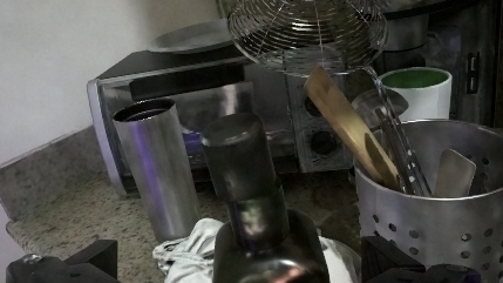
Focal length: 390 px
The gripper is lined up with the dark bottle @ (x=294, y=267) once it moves 23 millimeters right and 12 millimeters down.
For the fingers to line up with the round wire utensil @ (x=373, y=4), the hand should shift 125 millimeters right.
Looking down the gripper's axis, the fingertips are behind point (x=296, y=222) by 54 millimeters.
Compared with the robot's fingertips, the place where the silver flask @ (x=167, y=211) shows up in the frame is higher.
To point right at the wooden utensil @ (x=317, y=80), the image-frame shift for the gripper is up.
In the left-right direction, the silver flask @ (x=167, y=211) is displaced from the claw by 101 millimeters left.
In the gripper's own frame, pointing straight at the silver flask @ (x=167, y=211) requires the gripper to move down.
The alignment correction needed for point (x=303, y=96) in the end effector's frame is 83 millimeters right and 123 millimeters up.
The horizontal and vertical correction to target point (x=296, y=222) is 27 millimeters right and 5 millimeters up.
